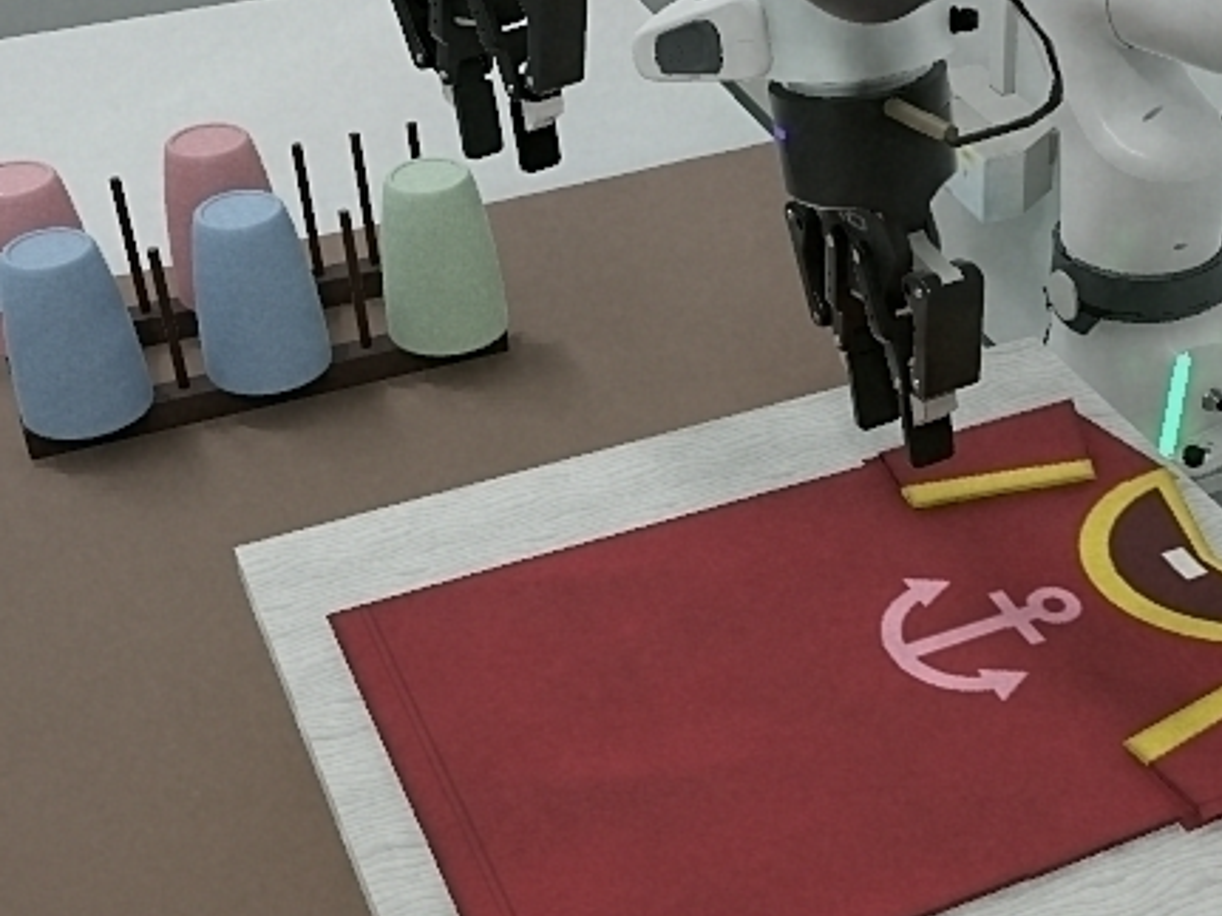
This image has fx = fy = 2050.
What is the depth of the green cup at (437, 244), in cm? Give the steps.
Real span ≈ 12.6 cm
Endpoints: (427, 156), (451, 353)
Span in pixels = √((451 − 427)² + (353 − 156)²) = 198 px
Distance = focal length × real span / span in pixels = 2050 × 12.6 / 198 = 130.5 cm
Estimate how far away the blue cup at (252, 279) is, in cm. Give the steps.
Real span ≈ 12.7 cm
Endpoints: (234, 190), (275, 393)
Span in pixels = √((275 − 234)² + (393 − 190)²) = 207 px
Distance = focal length × real span / span in pixels = 2050 × 12.7 / 207 = 125.8 cm
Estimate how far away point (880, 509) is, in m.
1.023
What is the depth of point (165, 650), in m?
1.103
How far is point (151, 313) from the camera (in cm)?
135.4
